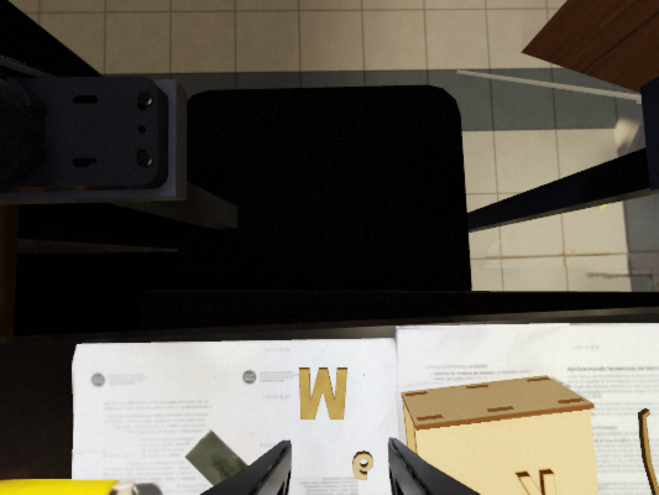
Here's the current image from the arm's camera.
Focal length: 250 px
How far from pixel x=522, y=345 is the white printed paper sheets at x=626, y=386? Give it in millimetres.
Answer:
roughly 76 mm
Is pixel x=458, y=239 or is the printed papers at x=193, y=392 the farther one from the camera?
Answer:
pixel x=458, y=239
What's the range from the camera to pixel x=78, y=421? Give it in millimetres.
Answer:
roughly 170 mm
Find the depth of the small wooden digit at x=362, y=472. Give it in millimetres.
Answer:
roughly 161 mm
What distance separates the white printed paper sheets at x=626, y=386 from the camera? Give it in millimetres.
Answer:
roughly 158 mm
